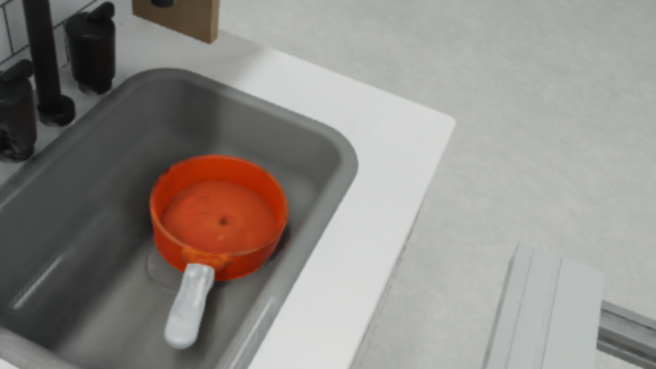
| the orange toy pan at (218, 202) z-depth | 0.472 m |
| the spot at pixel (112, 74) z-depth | 0.460 m |
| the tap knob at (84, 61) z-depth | 0.438 m |
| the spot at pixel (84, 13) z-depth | 0.441 m |
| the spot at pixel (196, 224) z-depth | 0.455 m |
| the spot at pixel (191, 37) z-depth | 0.531 m |
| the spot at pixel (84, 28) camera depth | 0.429 m |
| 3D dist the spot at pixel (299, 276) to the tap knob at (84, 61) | 0.202 m |
